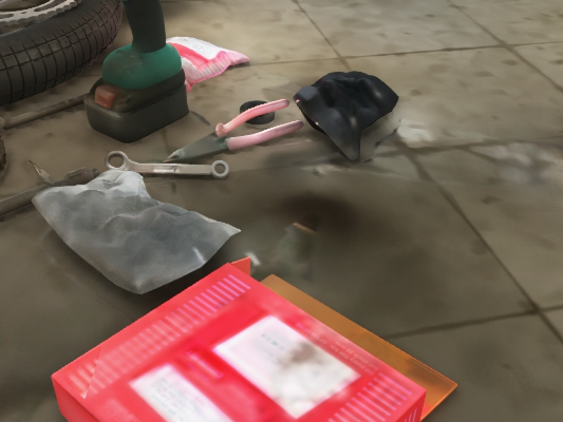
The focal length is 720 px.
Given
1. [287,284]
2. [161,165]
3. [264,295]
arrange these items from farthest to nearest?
1. [161,165]
2. [287,284]
3. [264,295]

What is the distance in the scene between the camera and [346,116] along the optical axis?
858 mm

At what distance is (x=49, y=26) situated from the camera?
92.9 centimetres

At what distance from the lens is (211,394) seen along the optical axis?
49.9cm

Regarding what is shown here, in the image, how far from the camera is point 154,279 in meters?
0.62

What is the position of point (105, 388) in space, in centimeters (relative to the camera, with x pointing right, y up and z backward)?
(-12.2, -12.3, -50.2)

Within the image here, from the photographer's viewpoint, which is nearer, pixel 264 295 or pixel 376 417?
pixel 376 417

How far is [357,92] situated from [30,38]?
414 millimetres

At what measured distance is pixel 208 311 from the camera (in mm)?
566

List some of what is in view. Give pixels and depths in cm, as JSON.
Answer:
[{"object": "pink handled pliers", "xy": [207, 142], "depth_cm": 84.1}, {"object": "black rag", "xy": [341, 104], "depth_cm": 87.9}, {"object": "green cordless drill", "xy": [148, 65], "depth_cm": 83.7}, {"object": "plastic bag", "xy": [126, 242], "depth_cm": 65.4}, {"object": "small silver spanner", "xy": [199, 169], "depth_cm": 79.8}]

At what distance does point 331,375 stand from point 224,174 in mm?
338

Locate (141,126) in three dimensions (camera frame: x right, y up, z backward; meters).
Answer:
(-0.165, 0.100, -0.853)

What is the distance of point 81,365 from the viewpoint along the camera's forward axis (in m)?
0.52

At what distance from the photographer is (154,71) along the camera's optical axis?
84.2 centimetres

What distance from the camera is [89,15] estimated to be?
98.4 centimetres

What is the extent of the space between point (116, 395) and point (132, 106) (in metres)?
0.42

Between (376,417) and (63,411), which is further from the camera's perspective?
(63,411)

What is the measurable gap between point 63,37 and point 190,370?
1.899ft
